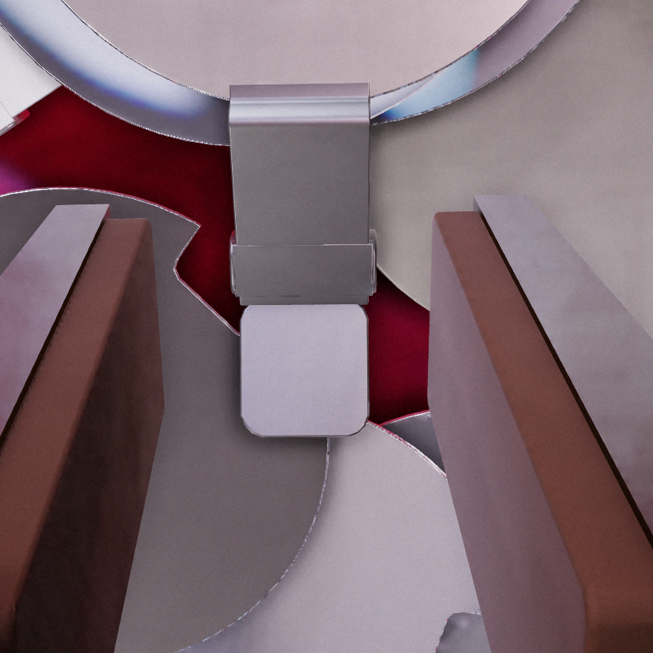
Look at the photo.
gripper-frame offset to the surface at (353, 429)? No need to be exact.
Right 1 centimeter, then down 2 centimeters, then forward 3 centimeters.

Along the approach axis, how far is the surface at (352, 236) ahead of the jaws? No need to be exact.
3 centimeters.

